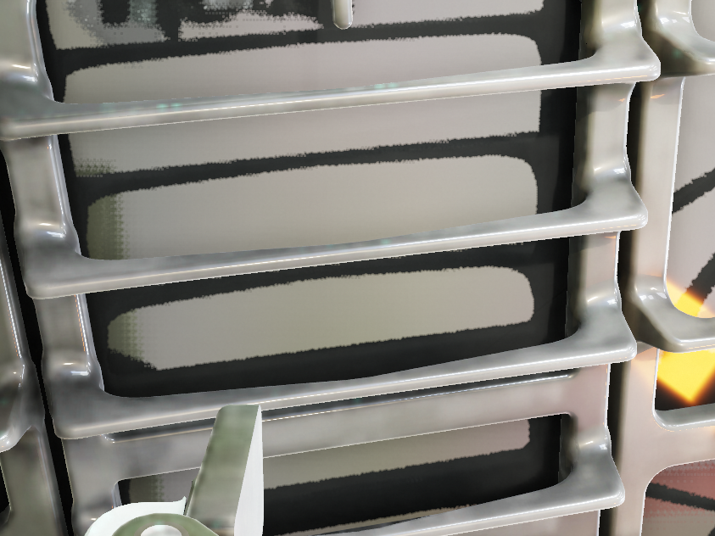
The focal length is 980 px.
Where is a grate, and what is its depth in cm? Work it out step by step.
Pixel: (101, 427)
Edges: (21, 271), (616, 271)
Size in pixels = 616 − 21 = 595 px
True size ≈ 20.9 cm
Depth = focal length × true size ÷ size in pixels = 980 × 20.9 ÷ 595 = 34.4 cm
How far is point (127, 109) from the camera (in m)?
0.28
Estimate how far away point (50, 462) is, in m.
0.36
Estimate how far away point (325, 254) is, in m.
0.31
